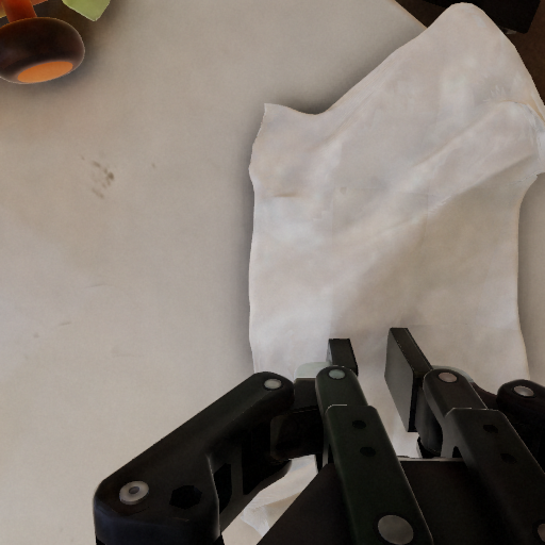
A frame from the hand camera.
The camera's distance to the point at (446, 280) comes out to 16.6 centimetres.
The camera's distance to the point at (247, 133) comes out to 16.8 centimetres.
The camera's distance to the point at (423, 485) comes out to 8.9 centimetres.
The camera's distance to the point at (463, 298) comes out to 17.4 centimetres.
The camera's distance to the point at (1, 56) comes out to 13.6 centimetres.
The camera's distance to the point at (402, 448) comes out to 17.5 centimetres.
The point at (95, 157) lies at roughly 17.2 centimetres from the camera.
